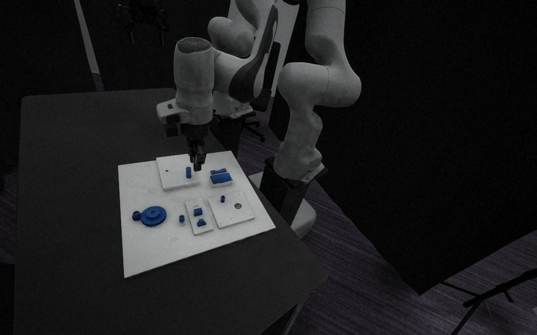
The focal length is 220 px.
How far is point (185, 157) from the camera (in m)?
0.79
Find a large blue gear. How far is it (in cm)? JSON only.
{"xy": [158, 220], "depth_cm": 59.3}
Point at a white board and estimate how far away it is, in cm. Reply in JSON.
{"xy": [178, 196], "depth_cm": 67.8}
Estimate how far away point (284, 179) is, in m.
0.83
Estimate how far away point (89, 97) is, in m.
1.00
